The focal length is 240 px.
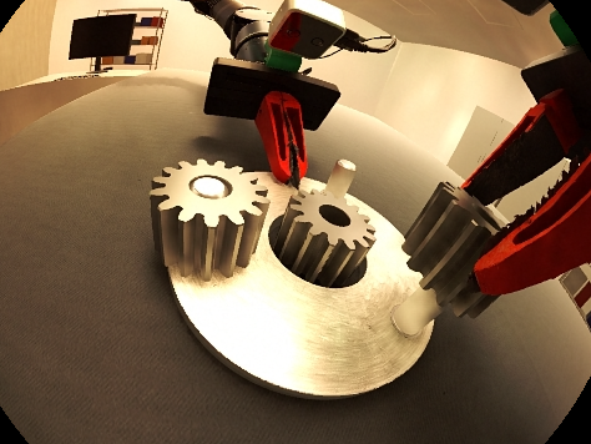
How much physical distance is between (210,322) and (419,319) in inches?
2.97

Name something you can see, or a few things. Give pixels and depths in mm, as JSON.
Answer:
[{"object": "gear", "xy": [451, 247], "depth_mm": 54}]

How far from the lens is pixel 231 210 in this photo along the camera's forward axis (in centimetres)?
6.9

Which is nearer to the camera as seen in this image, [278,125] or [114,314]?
[114,314]

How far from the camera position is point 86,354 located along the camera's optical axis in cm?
4.4

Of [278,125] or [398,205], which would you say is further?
[398,205]

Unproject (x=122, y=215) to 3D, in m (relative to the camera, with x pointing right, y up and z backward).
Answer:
(-0.084, 0.003, -0.093)

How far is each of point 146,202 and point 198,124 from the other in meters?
0.145

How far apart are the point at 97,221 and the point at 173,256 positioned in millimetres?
54

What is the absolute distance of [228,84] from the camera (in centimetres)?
15.1

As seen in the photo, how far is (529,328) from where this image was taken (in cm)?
12.0

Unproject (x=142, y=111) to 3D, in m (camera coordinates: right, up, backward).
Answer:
(-0.174, 0.126, -0.209)

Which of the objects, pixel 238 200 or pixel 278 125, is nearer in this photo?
pixel 238 200

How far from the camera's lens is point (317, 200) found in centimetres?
10.8

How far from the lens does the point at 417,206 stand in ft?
0.732

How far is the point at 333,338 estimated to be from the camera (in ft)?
0.242

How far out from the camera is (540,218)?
3.3cm
